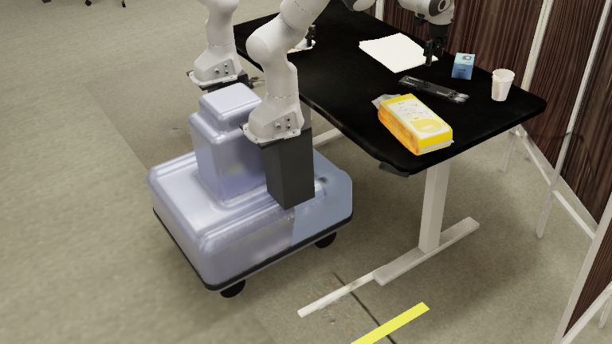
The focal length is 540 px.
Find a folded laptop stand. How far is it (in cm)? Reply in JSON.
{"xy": [413, 83], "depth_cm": 214.5}
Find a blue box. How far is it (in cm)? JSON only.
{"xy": [461, 65], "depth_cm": 213.6}
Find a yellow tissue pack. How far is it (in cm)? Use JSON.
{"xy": [410, 124], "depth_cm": 179.2}
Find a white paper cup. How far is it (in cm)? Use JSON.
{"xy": [500, 91], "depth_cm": 199.7}
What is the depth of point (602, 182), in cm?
200.4
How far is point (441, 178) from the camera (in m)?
2.17
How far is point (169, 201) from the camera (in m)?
2.22
